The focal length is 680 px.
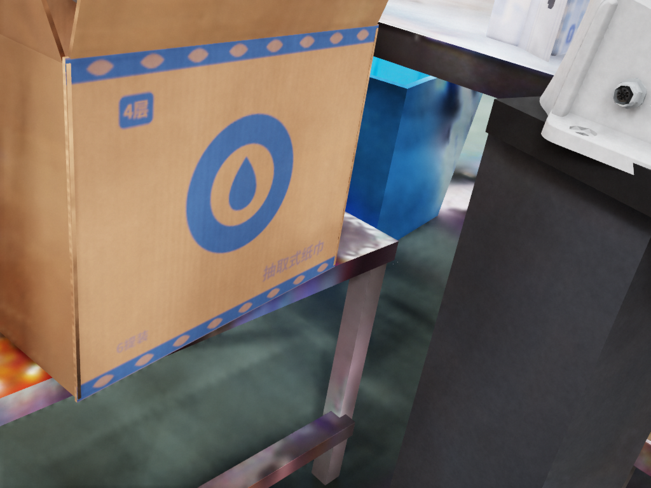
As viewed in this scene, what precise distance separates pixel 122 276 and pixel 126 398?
78.1 centimetres

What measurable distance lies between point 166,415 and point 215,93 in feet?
2.773

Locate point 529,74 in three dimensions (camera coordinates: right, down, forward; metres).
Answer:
(0.202, -0.168, 0.672)

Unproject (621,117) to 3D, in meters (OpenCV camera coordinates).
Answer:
(0.178, -0.076, 0.408)

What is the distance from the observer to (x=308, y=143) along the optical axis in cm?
72.8

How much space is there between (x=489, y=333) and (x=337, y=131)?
12.99 inches

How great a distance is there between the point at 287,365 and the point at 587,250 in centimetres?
107.5

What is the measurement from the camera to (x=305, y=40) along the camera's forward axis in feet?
2.145

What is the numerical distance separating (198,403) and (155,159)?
2.771ft

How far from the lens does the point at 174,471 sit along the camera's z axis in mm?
1161

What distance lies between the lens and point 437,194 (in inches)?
83.39

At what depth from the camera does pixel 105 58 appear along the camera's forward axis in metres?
0.487

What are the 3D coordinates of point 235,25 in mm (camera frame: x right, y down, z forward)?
(-75, -183, 567)

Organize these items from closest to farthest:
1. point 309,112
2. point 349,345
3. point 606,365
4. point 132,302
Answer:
1. point 606,365
2. point 132,302
3. point 309,112
4. point 349,345

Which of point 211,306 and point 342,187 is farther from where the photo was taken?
point 342,187

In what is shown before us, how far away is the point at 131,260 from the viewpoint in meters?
0.591

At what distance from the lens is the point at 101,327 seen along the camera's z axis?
59.6 cm

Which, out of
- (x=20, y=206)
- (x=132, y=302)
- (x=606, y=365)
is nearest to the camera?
(x=606, y=365)

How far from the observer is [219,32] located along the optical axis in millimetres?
558

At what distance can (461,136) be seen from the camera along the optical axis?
6.742 feet

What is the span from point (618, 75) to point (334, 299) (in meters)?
1.329

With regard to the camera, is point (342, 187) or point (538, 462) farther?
point (342, 187)

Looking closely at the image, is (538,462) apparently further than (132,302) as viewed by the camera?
No
